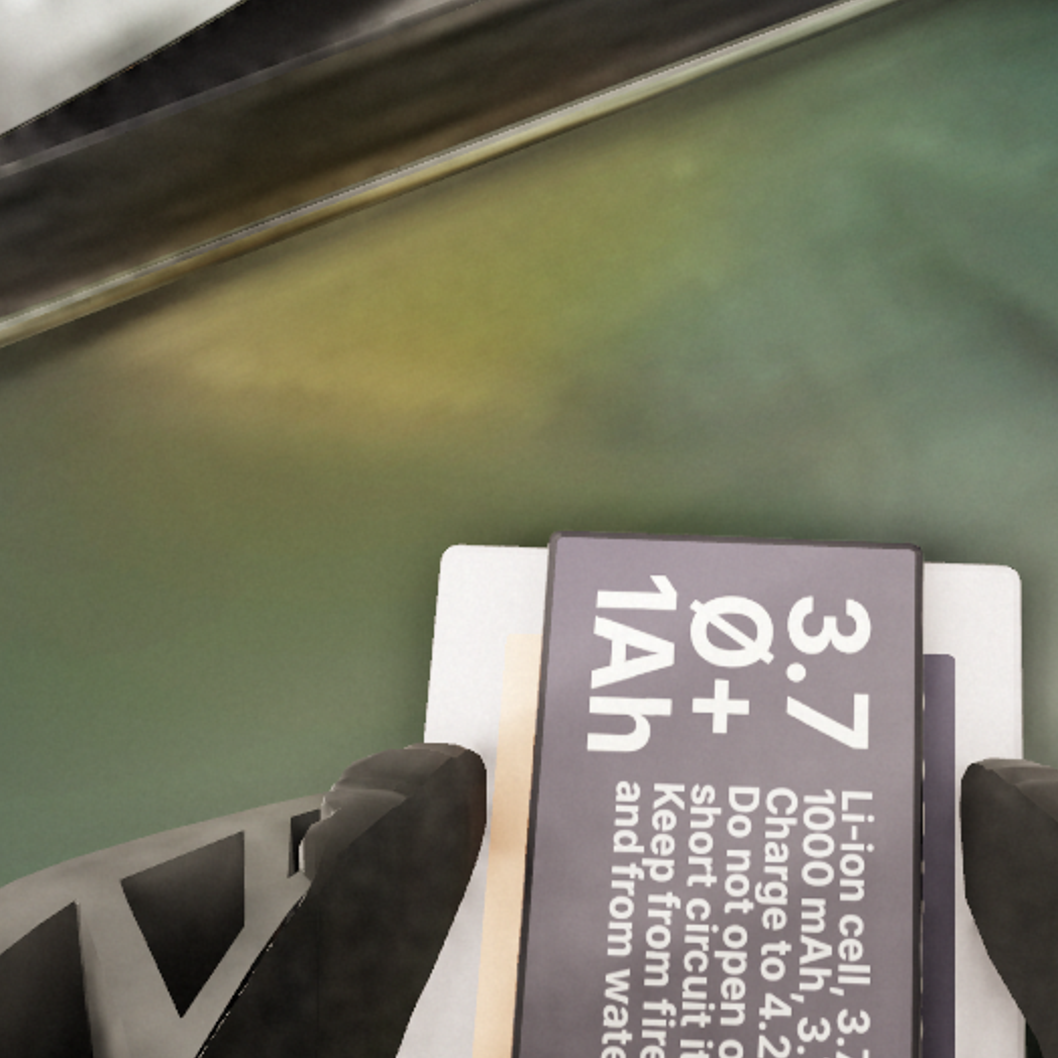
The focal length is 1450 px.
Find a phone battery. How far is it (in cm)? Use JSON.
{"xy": [711, 893], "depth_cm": 11.7}
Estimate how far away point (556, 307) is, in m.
0.146
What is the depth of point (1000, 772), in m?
0.114
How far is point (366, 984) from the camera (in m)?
0.094
